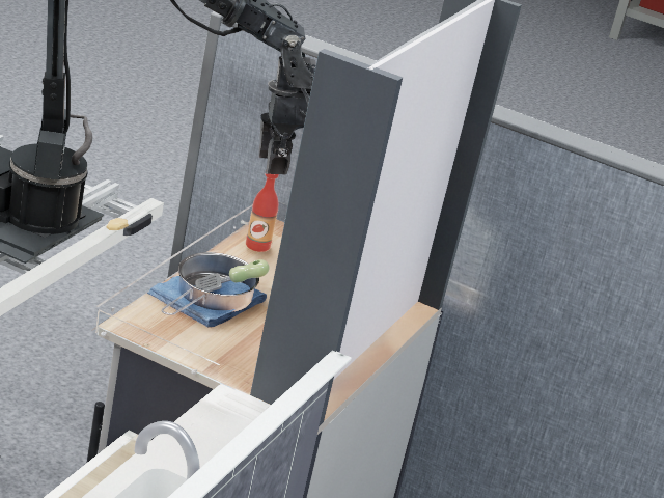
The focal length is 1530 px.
Is the point at (372, 332) further back in the scene than the point at (88, 273)? True or false?
=> False.
Is the blue cloth @ (199, 314) further back in the scene than the point at (46, 444)? True or false?
=> False.
Is the point at (156, 142) further back in the scene than the red sauce bottle @ (265, 217)? True or false?
=> True.
Is the point at (99, 372) further back in the scene than the point at (353, 376)? True or false?
=> True.
Give me the depth of the point at (426, 202). Reply in plain English.
=> About 1.82 m.
I want to know how far the blue cloth @ (199, 314) is from the point at (99, 372). Reply in plain English.
=> That's roughly 0.99 m.
